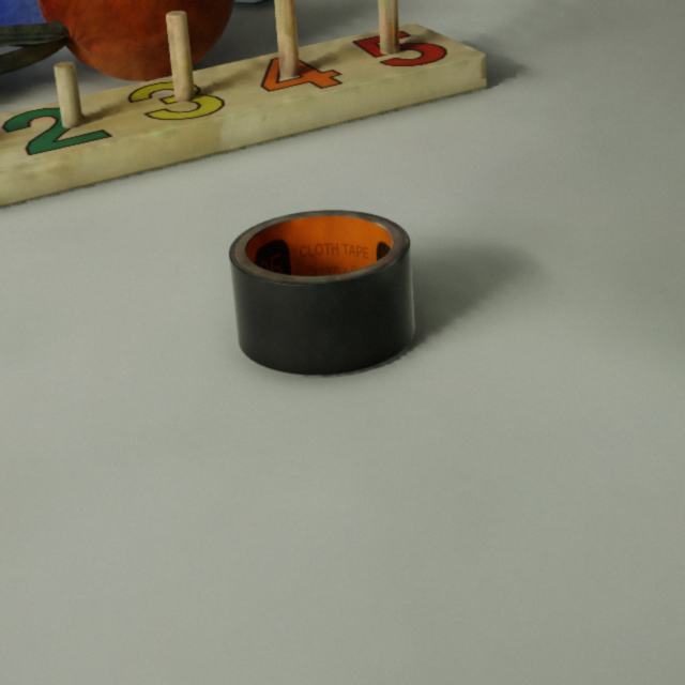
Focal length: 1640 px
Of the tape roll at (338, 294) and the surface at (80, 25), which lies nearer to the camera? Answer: Of the tape roll at (338, 294) and the surface at (80, 25), the shallower in depth is the tape roll at (338, 294).
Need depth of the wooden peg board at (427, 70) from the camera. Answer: The camera sees the wooden peg board at (427, 70) at a depth of 57.6 centimeters.
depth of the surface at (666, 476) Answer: From the lens, the surface at (666, 476) is about 35.6 centimeters away.
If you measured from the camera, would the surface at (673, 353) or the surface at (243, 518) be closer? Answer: Out of the surface at (673, 353) and the surface at (243, 518), closest to the camera is the surface at (243, 518).
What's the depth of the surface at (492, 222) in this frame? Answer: The camera sees the surface at (492, 222) at a depth of 48.5 centimeters.
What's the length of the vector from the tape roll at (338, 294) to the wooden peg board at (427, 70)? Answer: From the tape roll at (338, 294) to the wooden peg board at (427, 70) it is 20.1 centimeters.
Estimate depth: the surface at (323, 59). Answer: The z-distance from the camera to the surface at (323, 59) is 59.1 centimeters.
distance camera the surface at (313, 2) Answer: The distance from the camera to the surface at (313, 2) is 70.6 centimeters.
